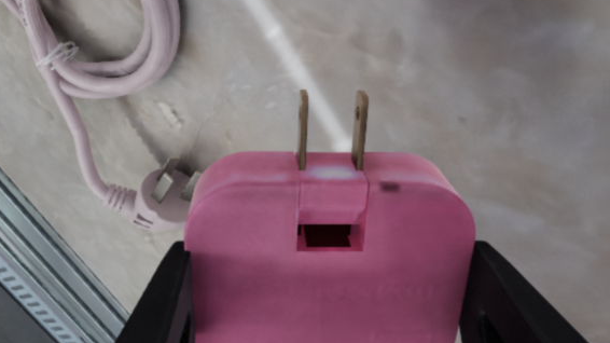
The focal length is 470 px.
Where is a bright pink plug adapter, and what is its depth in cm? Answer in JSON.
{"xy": [310, 261], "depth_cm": 10.4}
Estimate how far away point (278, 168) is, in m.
0.104
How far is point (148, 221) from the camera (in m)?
0.234
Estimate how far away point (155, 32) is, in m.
0.194
